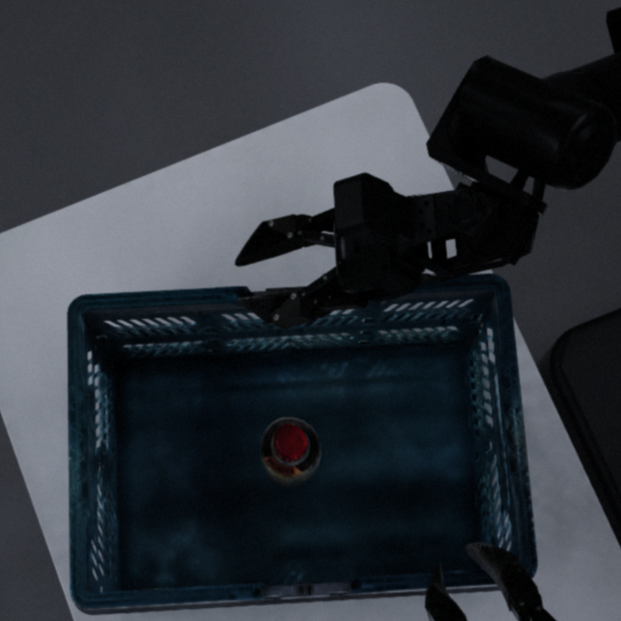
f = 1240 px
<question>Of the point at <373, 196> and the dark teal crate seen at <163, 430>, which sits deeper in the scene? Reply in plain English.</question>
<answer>As for the point at <373, 196> and the dark teal crate seen at <163, 430>, the farther away is the dark teal crate seen at <163, 430>.</answer>
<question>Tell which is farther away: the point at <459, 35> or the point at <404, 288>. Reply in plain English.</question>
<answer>Comparing the point at <404, 288> and the point at <459, 35>, the more distant object is the point at <459, 35>.</answer>
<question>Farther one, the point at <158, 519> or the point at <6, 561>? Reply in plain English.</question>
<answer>From the camera's viewpoint, the farther of the point at <158, 519> and the point at <6, 561> is the point at <6, 561>.</answer>
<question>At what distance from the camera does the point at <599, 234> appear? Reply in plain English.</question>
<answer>The z-distance from the camera to the point at <599, 234> is 2.31 m.</answer>
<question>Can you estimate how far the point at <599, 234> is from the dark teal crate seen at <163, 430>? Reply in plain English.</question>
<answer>In the real scene, the dark teal crate seen at <163, 430> and the point at <599, 234> are separated by 1.16 m, point to point.</answer>
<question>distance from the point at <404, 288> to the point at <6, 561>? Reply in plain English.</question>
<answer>Going straight from the point at <404, 288> to the point at <6, 561> covers 1.31 m.</answer>
